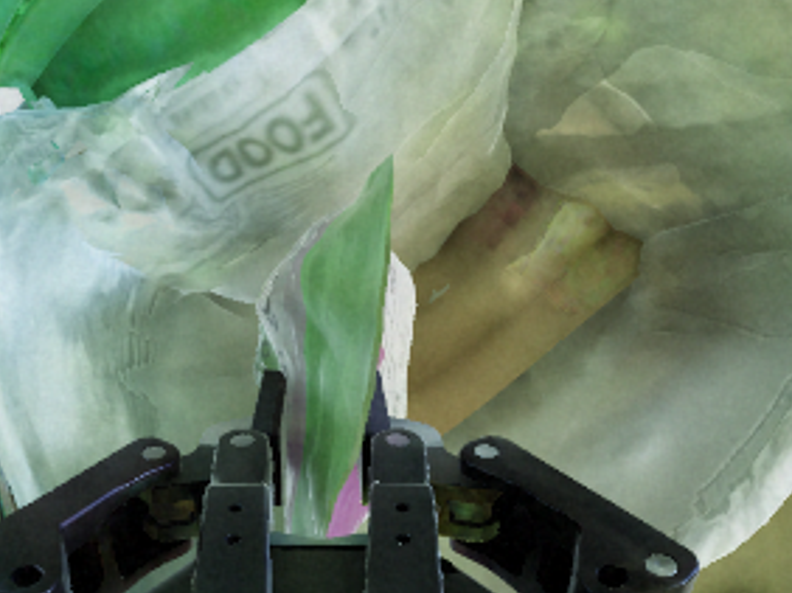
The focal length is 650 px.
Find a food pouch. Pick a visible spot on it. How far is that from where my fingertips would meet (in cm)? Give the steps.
Where the fingertips would meet: at (322, 399), depth ≈ 18.5 cm
Food pouch: at (330, 338), depth ≈ 14.4 cm
Ahead = object depth - fingertip depth = 14.4 - 18.5 = -4.1 cm
Right of the fingertips ≈ 0.2 cm
Down from the fingertips ≈ -2.3 cm
Total distance = sqrt(ahead^2 + right^2 + down^2) = sqrt((-4.1)^2 + 0.2^2 + (-2.3)^2) = 4.7 cm
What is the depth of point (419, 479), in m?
0.12
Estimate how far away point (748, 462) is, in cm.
14.4
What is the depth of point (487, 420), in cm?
32.3
